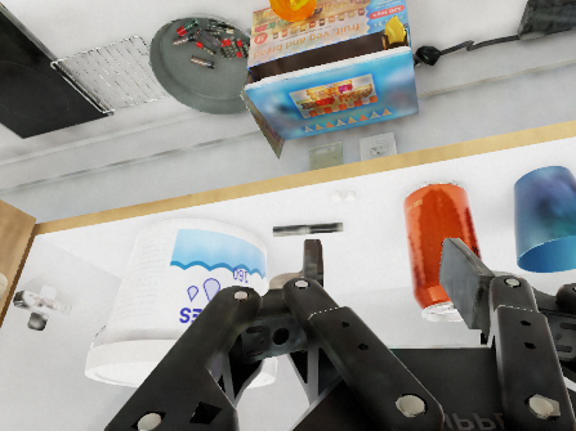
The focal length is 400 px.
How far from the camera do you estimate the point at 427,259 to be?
336 millimetres

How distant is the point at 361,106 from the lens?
0.723 metres

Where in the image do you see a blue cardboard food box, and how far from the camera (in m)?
(299,98), 0.694 m

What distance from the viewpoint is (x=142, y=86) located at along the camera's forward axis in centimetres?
95.9

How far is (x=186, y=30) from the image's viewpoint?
2.637 ft

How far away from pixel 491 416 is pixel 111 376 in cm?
44.4

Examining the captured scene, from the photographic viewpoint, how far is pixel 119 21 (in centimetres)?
81.8

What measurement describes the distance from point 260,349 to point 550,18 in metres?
0.892

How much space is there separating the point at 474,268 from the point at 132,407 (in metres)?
0.111

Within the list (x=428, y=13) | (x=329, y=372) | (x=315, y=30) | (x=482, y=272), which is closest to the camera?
(x=329, y=372)

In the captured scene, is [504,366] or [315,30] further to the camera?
[315,30]

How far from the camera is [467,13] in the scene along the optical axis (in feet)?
2.494

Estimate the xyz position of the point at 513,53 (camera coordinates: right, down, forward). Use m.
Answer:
(0.453, -0.325, 0.773)

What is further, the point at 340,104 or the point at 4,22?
the point at 4,22

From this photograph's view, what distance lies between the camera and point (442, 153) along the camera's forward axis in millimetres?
353

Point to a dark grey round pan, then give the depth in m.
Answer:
(226, 88), 0.944 m

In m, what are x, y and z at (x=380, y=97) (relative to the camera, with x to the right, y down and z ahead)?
(0.166, -0.210, 0.700)

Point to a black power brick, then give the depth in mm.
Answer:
[550, 17], 725 mm

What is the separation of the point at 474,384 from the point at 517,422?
0.016 meters

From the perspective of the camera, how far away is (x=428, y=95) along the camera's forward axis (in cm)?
81.1
